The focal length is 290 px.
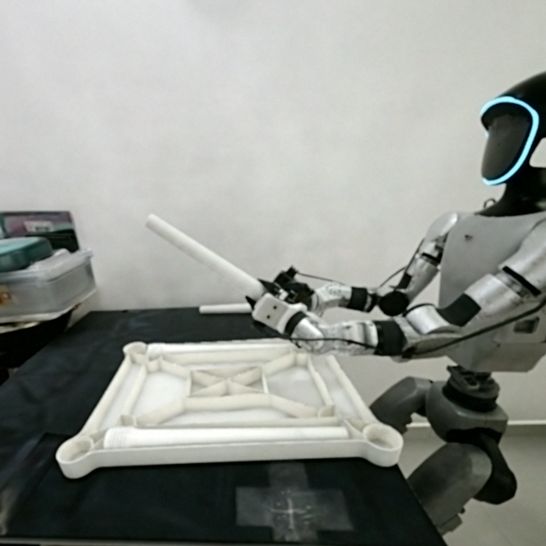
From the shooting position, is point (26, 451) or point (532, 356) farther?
point (532, 356)

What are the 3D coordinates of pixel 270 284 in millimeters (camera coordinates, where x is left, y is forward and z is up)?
(15, 595, -36)

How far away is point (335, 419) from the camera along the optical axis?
52.5 cm

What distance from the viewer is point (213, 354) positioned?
741mm

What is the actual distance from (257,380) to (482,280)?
0.460 meters

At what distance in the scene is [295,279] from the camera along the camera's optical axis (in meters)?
0.733

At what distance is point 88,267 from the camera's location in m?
0.992

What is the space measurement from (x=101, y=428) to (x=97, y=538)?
8.76 inches

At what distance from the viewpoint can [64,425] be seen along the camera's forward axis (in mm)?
495

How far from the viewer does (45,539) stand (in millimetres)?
298

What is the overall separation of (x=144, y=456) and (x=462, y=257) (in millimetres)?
677

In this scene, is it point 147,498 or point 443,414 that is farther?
point 443,414

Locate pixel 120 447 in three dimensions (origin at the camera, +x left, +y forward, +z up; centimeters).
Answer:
(26.2, 41.4, -30.2)

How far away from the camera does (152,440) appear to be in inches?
17.00

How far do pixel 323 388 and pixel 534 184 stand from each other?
1.596 feet

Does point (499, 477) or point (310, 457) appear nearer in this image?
point (310, 457)

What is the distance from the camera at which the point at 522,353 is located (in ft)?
1.902
